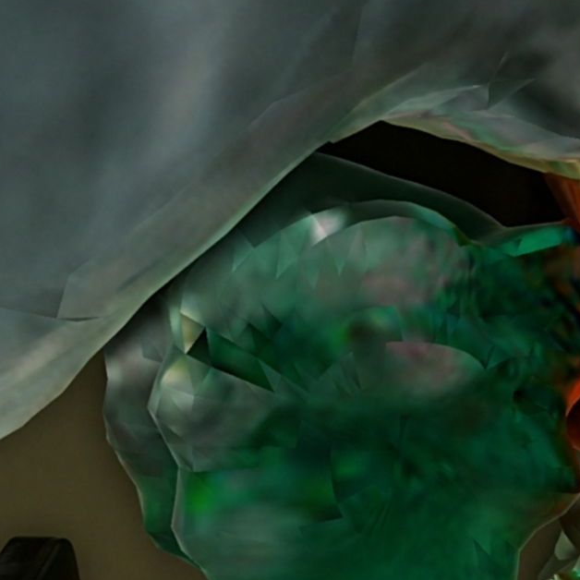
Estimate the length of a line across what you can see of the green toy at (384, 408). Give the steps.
True span: about 6.9 cm
Edges: (206, 577), (574, 228)
Span in pixels = sqrt((574 - 206)^2 + (577 - 228)^2) = 507 px
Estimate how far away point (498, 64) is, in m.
0.096
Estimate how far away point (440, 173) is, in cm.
15.3
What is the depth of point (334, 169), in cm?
11.8
